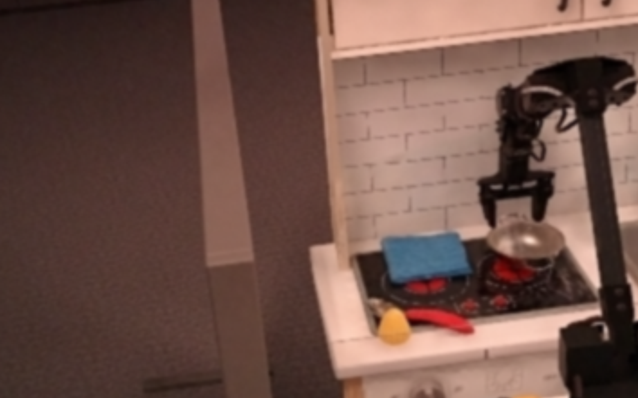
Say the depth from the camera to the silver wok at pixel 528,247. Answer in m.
1.33 m
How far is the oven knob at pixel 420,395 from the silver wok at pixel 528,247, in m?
0.28 m
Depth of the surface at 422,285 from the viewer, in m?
1.28 m
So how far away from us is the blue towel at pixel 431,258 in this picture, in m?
1.32 m
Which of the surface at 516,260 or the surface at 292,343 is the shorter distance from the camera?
The surface at 516,260
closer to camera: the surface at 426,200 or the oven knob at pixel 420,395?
The oven knob at pixel 420,395
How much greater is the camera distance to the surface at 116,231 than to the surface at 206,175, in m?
1.79 m
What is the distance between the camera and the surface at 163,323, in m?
2.42 m
